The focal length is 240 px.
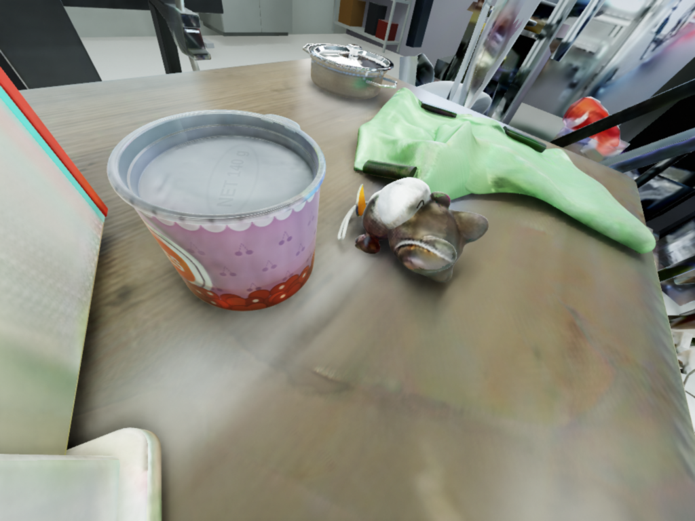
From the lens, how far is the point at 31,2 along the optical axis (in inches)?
10.40

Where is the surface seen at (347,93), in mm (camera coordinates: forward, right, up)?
(281, 0, 193)

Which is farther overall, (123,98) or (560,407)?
(123,98)

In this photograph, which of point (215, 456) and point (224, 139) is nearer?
point (215, 456)

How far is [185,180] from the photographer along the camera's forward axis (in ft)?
0.277

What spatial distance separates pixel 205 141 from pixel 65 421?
3.96 inches

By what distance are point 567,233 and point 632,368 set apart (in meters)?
0.104

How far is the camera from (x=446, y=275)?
5.10 inches

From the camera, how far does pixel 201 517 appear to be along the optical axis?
0.068 metres

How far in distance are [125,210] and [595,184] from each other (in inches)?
13.83

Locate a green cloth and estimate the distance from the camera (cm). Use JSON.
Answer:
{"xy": [460, 163], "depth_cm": 17.4}

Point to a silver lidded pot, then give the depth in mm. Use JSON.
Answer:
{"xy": [327, 53], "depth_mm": 283}

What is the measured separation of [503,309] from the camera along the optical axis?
0.131 m

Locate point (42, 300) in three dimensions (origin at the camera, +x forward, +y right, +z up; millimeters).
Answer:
(67, -85, -11)

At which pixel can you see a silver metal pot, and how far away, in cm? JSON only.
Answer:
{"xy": [360, 81], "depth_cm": 27.3}

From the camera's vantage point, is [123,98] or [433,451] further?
[123,98]

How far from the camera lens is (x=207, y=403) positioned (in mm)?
84

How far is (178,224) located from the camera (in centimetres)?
6.7

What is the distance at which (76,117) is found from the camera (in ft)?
0.571

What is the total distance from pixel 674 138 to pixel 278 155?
16.94 inches
